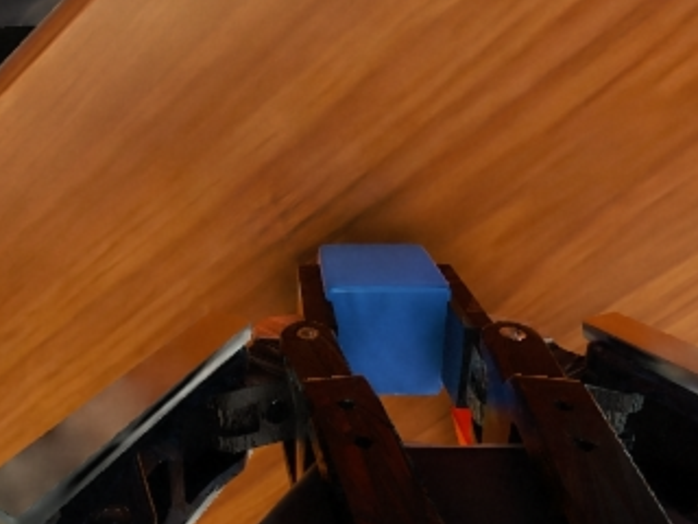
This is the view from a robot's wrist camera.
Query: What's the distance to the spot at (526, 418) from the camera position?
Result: Close to 0.097 metres.
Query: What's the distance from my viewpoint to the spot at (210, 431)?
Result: I'd estimate 0.117 metres.
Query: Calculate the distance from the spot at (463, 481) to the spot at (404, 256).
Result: 0.079 metres
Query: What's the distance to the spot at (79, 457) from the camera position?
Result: About 0.078 metres.
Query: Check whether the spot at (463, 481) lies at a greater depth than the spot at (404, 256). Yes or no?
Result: no
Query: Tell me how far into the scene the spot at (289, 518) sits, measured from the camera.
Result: It's 0.081 metres away.
